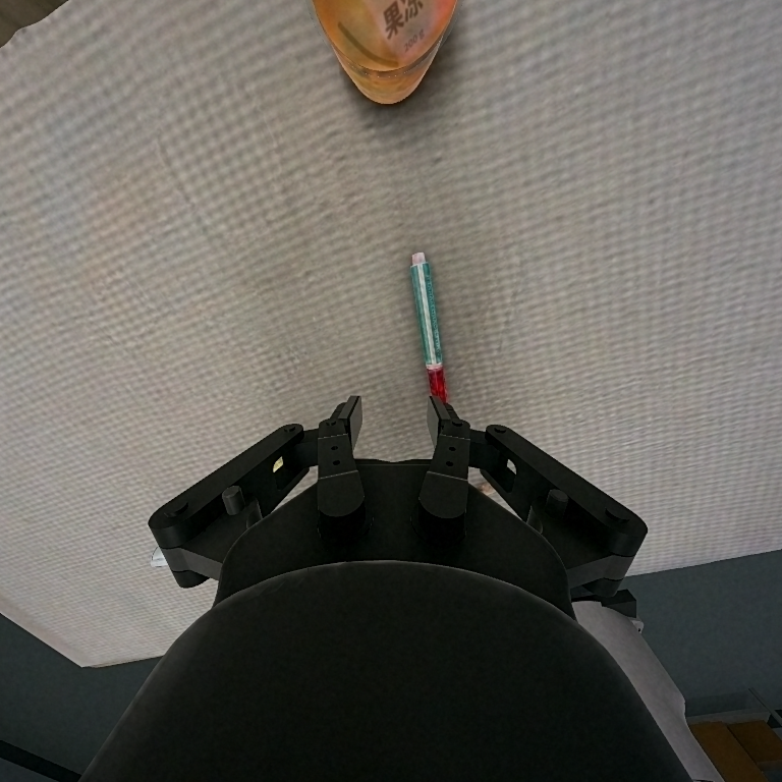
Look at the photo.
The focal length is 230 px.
**Question:** Would you say the end effector should go up or down, in its camera view, to point directly at the spot at pixel 683,331?
**Answer:** up

**Question:** what move, relative to the hand itself, reaches the spot at pixel 424,152
I need it in m. Positive means right and down and forward.
**Answer:** (0.022, -0.181, 0.094)

**Question:** Does the spot at pixel 683,331 lie left or right of the jaws?
**Answer:** right

**Question:** In the photo, does the spot at pixel 762,376 appear to the left of the hand? Return a boolean.
**Answer:** false

**Question:** How far does the TCP still need to travel forward to reach the level of the spot at pixel 762,376 (m)?
**Answer:** 0.094

